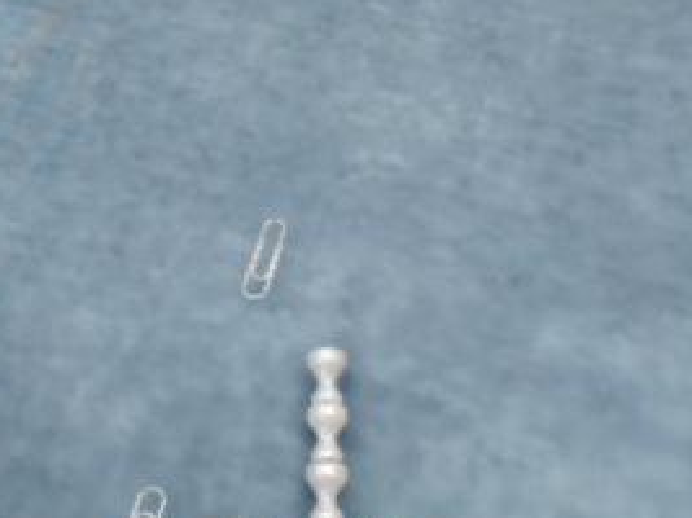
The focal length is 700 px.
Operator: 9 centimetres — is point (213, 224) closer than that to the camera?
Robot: No.
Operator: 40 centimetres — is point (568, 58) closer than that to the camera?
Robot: Yes.
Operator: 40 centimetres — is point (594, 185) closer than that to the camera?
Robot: Yes.
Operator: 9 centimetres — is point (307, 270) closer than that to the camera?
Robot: No.
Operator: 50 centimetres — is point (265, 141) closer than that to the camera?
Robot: Yes.
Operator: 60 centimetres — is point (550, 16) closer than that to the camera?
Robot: Yes.
